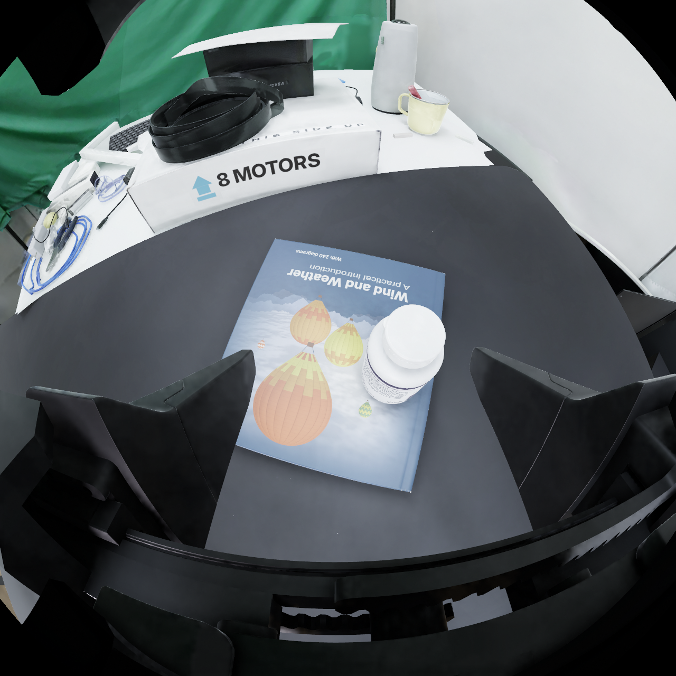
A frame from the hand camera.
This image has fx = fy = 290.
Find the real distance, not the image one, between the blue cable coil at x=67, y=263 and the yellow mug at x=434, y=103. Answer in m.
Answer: around 0.865 meters
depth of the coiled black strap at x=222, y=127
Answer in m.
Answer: around 0.324 meters
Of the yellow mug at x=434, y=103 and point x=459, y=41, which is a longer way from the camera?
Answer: point x=459, y=41
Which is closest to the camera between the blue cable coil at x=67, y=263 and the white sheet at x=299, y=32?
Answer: the white sheet
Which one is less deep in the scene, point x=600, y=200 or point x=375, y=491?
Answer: point x=375, y=491
